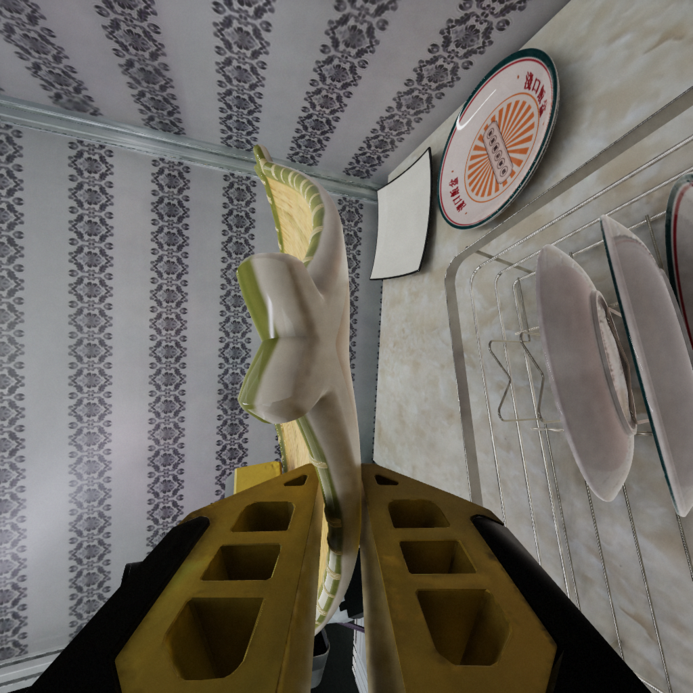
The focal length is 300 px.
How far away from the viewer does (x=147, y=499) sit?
0.654m

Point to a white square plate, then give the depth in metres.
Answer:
[396, 210], 0.665 metres

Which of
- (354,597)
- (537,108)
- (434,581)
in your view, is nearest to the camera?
(434,581)

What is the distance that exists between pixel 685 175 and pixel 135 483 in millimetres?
875

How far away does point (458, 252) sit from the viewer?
489 mm

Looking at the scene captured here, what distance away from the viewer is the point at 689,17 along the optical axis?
24.3 cm

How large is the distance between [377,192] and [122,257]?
567mm

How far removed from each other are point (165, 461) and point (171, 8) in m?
0.748

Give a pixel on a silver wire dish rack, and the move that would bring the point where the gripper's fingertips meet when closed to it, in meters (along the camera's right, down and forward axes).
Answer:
[671,114], offset (0.186, -0.172, 0.081)

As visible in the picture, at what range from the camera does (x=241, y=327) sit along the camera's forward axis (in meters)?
0.700

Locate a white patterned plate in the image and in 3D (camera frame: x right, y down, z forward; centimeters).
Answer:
(467,190), at (18.3, -23.6, 45.6)

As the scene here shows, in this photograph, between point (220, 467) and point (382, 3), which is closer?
point (382, 3)

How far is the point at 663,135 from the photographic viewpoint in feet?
0.841

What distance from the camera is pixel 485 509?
6.3 centimetres

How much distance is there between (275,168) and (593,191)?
1.062ft

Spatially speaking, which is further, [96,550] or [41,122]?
[96,550]

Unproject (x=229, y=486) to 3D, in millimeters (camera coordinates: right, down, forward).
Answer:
(-91, 109, 233)

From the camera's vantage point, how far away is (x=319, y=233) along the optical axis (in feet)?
0.239

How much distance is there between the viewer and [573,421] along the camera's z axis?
6.19 inches

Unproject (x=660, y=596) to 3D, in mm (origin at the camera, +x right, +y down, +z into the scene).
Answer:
(262, 208, 251)
